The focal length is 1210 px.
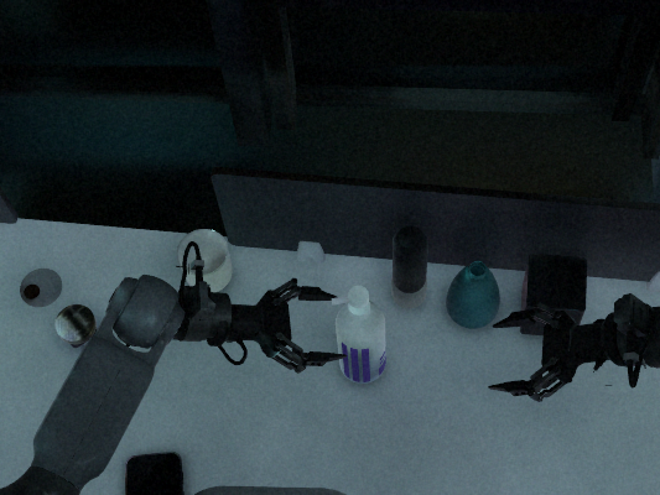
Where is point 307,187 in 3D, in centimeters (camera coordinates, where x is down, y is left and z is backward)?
(-8.6, 3.2, -173.4)

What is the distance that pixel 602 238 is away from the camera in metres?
1.77

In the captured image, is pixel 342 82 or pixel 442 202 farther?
pixel 342 82

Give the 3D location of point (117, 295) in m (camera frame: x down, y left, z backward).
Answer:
(0.062, 0.278, -1.577)

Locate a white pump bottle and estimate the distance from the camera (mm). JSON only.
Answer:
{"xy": [359, 328], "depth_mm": 1677}

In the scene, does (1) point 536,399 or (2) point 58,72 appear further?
(2) point 58,72

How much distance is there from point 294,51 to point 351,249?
59.6cm

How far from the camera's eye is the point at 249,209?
5.969 ft

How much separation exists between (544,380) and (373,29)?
0.95 m

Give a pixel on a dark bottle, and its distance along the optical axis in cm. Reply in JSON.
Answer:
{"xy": [410, 286], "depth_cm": 182.3}

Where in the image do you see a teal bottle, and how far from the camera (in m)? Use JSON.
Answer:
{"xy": [473, 298], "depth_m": 1.800}

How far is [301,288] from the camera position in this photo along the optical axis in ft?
5.65

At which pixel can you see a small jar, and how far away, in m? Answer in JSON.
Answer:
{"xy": [68, 322], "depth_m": 1.874}

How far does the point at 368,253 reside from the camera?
6.255ft

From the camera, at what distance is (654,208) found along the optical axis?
167.7 cm

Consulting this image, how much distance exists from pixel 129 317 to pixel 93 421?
14.3 cm

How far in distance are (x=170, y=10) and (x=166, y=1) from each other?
0.085ft

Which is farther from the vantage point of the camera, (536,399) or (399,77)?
(399,77)

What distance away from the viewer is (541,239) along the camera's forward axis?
70.66 inches

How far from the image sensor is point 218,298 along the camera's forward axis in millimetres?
1630

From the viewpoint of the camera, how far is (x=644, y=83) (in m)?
2.39
